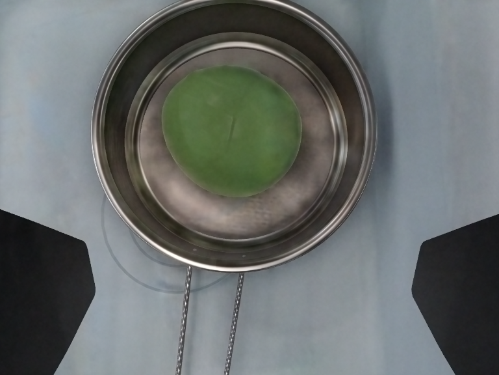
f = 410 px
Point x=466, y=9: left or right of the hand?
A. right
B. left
A
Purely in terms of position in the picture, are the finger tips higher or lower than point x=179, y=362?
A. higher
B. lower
A
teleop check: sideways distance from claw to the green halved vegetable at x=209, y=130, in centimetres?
1.4 centimetres left.
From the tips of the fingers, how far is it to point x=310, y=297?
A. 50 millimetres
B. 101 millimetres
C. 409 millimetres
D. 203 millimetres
B
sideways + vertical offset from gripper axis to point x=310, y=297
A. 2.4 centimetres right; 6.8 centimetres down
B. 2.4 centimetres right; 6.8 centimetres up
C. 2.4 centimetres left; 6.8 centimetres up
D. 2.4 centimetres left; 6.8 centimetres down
A
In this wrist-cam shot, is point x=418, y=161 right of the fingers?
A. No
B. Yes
B
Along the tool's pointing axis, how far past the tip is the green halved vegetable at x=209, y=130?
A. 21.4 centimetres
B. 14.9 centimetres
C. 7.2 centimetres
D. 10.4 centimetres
C
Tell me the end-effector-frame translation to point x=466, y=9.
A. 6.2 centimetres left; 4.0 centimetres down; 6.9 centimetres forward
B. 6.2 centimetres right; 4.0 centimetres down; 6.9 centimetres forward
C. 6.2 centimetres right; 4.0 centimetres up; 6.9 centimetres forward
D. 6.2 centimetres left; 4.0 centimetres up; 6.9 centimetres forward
C
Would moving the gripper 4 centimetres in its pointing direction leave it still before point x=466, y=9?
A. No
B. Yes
B
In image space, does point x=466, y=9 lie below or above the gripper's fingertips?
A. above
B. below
A
